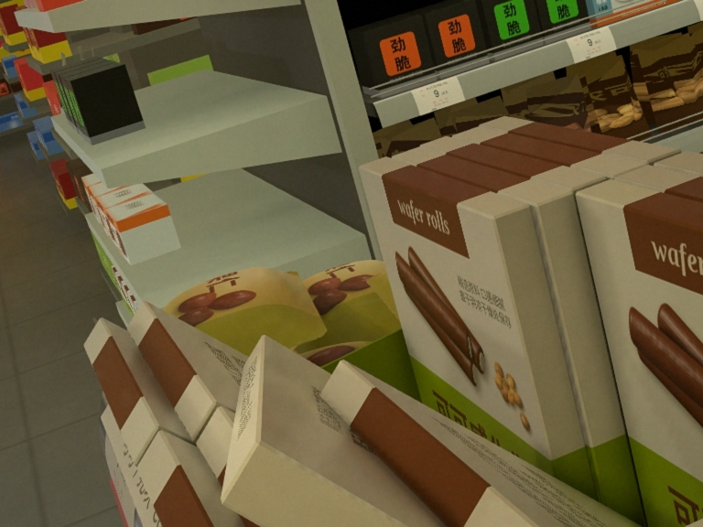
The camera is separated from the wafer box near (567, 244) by 28.3 centimeters.
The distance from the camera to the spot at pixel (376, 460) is 22.8 centimeters.
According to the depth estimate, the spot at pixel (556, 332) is 28.9 centimeters from the camera.
